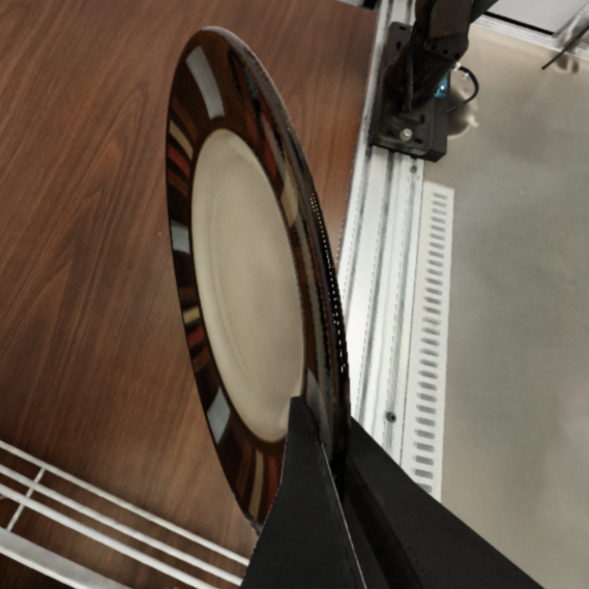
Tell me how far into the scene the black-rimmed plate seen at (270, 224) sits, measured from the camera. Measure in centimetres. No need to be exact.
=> About 12 centimetres.
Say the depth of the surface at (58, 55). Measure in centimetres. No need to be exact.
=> About 28 centimetres.
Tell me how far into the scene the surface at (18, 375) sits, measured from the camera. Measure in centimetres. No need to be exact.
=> About 24 centimetres.
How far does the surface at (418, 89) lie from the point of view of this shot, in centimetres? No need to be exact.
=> About 34 centimetres.
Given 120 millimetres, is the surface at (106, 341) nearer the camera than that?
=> No.
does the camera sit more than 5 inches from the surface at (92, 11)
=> Yes.
